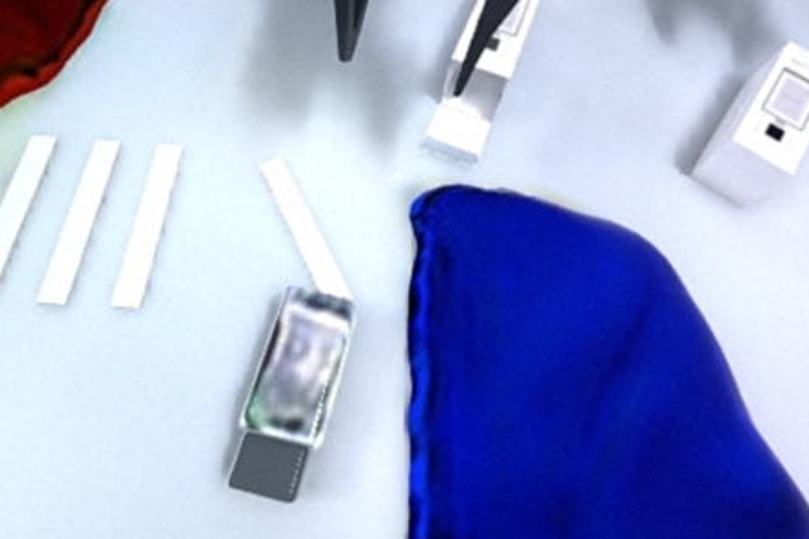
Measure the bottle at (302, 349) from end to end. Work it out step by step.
Actual span ~ 7.0 cm
Edges: (279, 439), (318, 292)
Apparent span = sqrt((318 - 279)**2 + (439 - 292)**2) = 152 px
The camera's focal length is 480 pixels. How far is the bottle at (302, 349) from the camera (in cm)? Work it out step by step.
Distance from the camera = focal length * actual span / apparent span = 480 * 7.0 / 152 = 22.1 cm
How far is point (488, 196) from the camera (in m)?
0.277
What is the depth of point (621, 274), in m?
0.239
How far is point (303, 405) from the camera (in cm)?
22.0
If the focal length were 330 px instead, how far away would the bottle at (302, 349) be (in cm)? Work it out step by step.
Distance from the camera = focal length * actual span / apparent span = 330 * 7.0 / 152 = 15.2 cm
